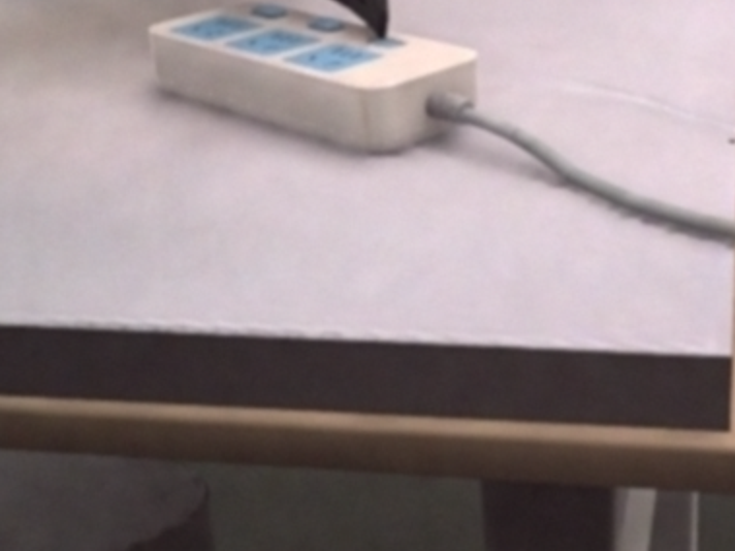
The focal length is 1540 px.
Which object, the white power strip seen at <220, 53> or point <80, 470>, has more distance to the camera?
point <80, 470>
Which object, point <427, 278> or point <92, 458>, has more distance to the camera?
point <92, 458>
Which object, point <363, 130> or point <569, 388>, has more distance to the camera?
point <363, 130>
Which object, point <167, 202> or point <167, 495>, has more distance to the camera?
point <167, 495>
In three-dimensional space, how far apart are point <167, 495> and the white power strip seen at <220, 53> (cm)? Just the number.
61.1
